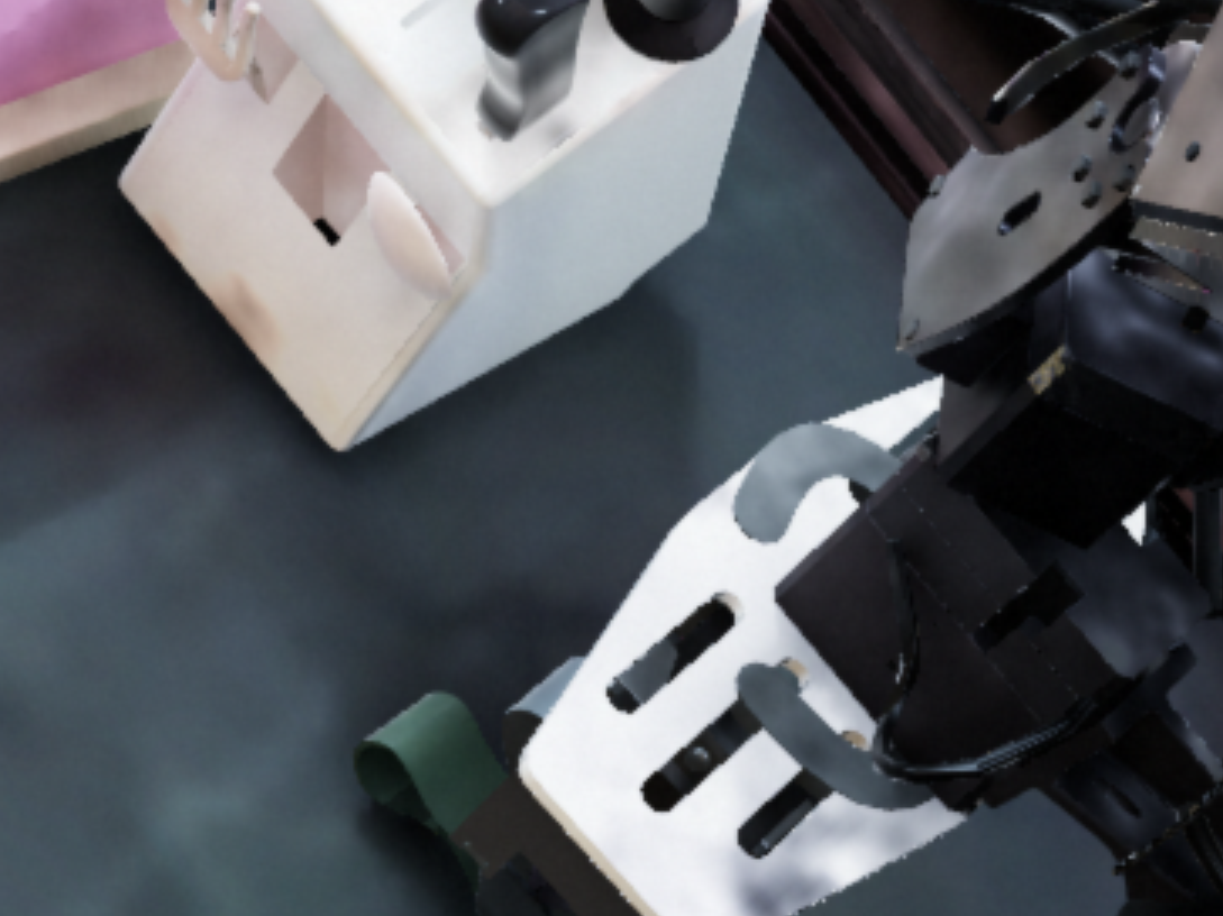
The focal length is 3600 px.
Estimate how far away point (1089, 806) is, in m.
0.56
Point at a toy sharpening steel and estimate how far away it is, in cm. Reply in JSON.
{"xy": [658, 11], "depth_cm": 61.6}
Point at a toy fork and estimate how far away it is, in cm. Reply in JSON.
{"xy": [224, 55], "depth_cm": 63.4}
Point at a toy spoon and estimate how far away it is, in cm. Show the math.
Location: (422, 257)
Edge pixels: (370, 185), (439, 299)
Span in the image = √((439 - 370)² + (299 - 185)²) = 133 px
True span ≈ 2.4 cm
Distance from the camera = focal length × true span / span in the image = 3600 × 2.4 / 133 = 65.0 cm
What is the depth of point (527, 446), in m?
0.74
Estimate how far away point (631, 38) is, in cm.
62.2
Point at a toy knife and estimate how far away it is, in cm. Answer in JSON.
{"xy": [517, 62], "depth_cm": 57.8}
